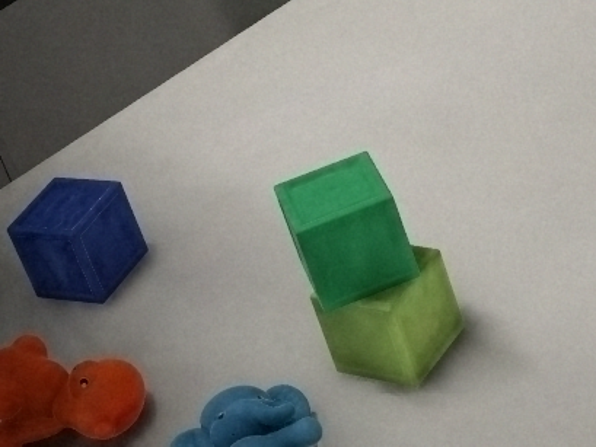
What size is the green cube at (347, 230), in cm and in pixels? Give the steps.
True size ≈ 7.4 cm
Opposite edges: (323, 167), (372, 295)
Size in the image = sqrt((372 - 323)^2 + (295 - 167)^2) = 137 px
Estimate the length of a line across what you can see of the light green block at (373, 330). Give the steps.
True size ≈ 7.4 cm
Opposite edges: (328, 347), (456, 300)
Size in the image = sqrt((456 - 328)^2 + (347 - 300)^2) = 136 px
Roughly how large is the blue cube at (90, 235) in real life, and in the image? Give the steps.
True size ≈ 7.4 cm
Opposite edges: (21, 264), (135, 217)
Size in the image = sqrt((135 - 21)^2 + (264 - 217)^2) = 123 px
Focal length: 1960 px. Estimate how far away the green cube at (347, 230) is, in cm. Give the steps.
Depth = focal length * true size / size in the image = 1960 * 7.4 / 137 = 105.9 cm
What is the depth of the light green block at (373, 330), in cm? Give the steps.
Depth = focal length * true size / size in the image = 1960 * 7.4 / 136 = 106.6 cm
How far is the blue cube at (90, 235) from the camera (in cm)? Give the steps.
Depth = focal length * true size / size in the image = 1960 * 7.4 / 123 = 117.9 cm
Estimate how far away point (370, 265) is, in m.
1.032
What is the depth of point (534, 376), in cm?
103.8
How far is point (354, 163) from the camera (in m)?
1.055
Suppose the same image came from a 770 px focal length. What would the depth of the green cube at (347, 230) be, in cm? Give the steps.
Depth = focal length * true size / size in the image = 770 * 7.4 / 137 = 41.6 cm
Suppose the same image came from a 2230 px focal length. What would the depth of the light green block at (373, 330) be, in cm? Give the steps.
Depth = focal length * true size / size in the image = 2230 * 7.4 / 136 = 121.3 cm
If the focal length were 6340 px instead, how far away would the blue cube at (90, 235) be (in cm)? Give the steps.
Depth = focal length * true size / size in the image = 6340 * 7.4 / 123 = 381.4 cm
